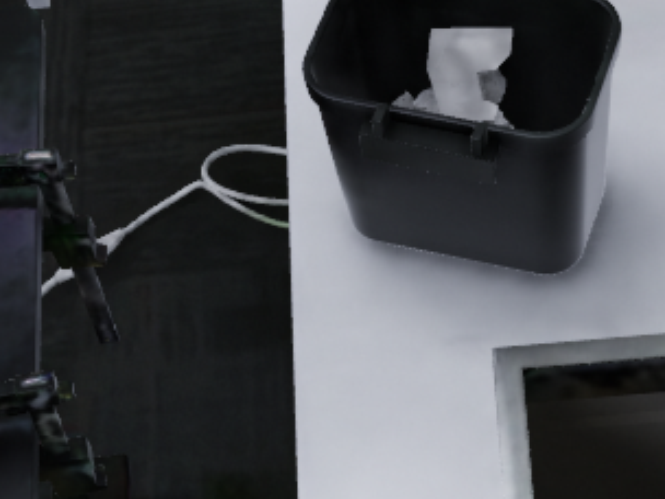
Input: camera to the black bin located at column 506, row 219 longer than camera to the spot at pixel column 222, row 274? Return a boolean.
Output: False
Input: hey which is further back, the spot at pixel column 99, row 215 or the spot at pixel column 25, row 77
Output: spot at pixel column 99, row 215
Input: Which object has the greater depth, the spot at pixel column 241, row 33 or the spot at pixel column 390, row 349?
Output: spot at pixel column 241, row 33
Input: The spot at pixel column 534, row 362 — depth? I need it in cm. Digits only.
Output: 151
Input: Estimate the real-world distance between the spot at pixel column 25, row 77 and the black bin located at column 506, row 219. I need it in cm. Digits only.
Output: 47
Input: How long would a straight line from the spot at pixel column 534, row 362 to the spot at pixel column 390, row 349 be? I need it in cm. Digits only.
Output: 10
